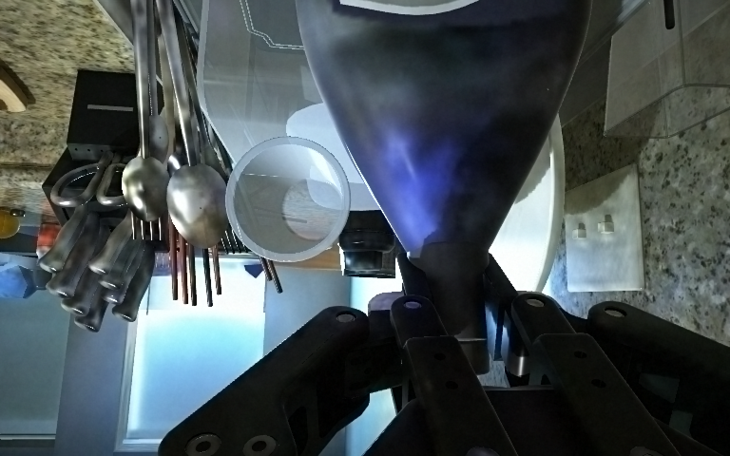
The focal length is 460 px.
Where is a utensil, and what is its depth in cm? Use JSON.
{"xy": [182, 192], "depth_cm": 33.6}
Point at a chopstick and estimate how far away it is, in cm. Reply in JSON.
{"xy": [192, 286], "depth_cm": 44.0}
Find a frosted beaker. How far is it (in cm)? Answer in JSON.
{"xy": [285, 193], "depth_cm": 37.0}
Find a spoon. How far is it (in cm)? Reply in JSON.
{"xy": [133, 179], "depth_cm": 33.3}
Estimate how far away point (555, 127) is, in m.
0.299
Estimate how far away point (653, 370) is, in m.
0.117
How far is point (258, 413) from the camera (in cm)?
8.6
